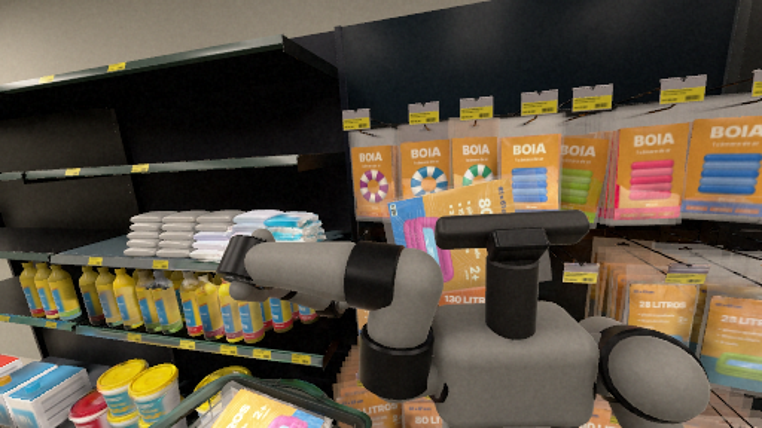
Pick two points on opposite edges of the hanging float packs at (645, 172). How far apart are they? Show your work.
Physical size ~ 30.7 cm
Opposite edges: (645, 104), (645, 224)
Apparent size = 224 - 104 = 120 px
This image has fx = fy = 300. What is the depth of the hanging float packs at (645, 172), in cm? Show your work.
Distance = focal length * physical size / apparent size = 300 * 30.7 / 120 = 76.8 cm
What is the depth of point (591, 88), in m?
0.700
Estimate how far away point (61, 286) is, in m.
1.435
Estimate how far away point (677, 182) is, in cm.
76.2
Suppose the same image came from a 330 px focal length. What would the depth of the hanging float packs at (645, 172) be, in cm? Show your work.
Distance = focal length * physical size / apparent size = 330 * 30.7 / 120 = 84.4 cm
